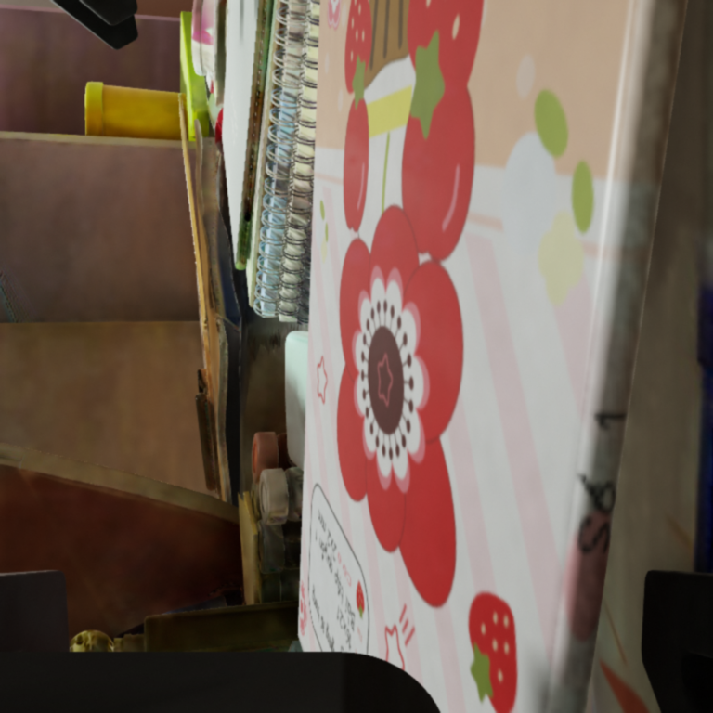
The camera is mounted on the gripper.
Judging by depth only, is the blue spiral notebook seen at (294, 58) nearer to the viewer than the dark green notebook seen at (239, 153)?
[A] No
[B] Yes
B
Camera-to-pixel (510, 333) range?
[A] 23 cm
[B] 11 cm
B
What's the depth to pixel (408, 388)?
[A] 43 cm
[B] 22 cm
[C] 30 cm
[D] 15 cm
D
